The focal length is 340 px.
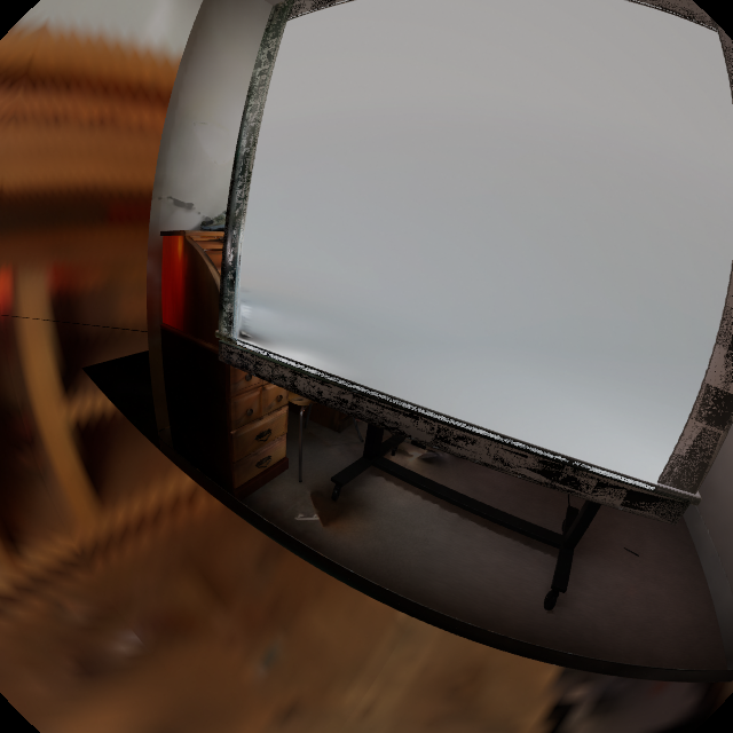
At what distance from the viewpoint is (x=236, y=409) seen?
1.235 m

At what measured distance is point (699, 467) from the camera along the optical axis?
460 millimetres

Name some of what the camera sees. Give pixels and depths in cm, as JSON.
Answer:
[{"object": "wooden seat", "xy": [305, 401], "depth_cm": 162.5}, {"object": "desk drawer", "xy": [263, 446], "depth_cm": 146.2}]

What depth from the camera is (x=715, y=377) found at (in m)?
0.431

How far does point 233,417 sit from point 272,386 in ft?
0.760

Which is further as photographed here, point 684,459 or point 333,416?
point 333,416

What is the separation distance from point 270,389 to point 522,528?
1271 mm

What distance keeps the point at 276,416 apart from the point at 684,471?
1.486 meters

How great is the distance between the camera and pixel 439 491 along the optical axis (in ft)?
4.919

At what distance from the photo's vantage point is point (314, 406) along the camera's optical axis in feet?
7.064

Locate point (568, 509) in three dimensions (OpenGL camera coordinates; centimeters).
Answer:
(102.8, -72.5, -140.1)

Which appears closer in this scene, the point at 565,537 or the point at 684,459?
the point at 684,459

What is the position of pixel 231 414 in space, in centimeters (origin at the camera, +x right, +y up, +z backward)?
(-51.9, -18.3, -122.6)

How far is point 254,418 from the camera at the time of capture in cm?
135.5

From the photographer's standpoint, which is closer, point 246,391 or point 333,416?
point 246,391

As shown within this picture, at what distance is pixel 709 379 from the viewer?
1.444ft

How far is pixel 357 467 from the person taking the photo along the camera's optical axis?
5.267 ft

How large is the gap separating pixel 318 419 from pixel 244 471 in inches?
32.96
